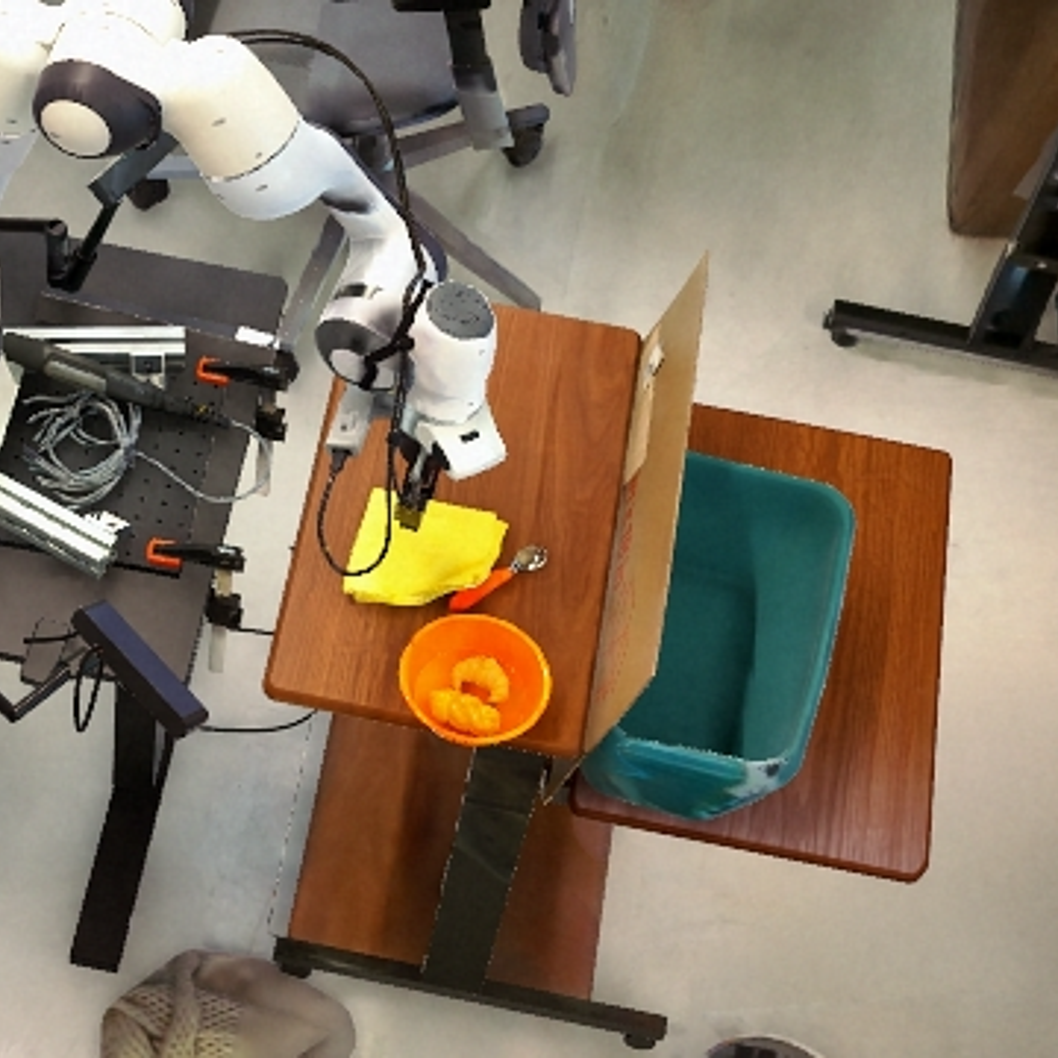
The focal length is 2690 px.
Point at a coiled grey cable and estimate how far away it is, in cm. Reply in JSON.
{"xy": [119, 465], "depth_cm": 303.2}
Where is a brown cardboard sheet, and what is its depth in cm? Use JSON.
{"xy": [650, 477], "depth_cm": 301.5}
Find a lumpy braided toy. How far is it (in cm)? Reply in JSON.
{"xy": [456, 709], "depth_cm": 285.9}
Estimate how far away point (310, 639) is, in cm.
293.1
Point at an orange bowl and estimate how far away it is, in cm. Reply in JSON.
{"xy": [430, 653], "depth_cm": 291.8}
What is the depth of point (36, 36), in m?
2.540
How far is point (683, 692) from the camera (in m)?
3.054
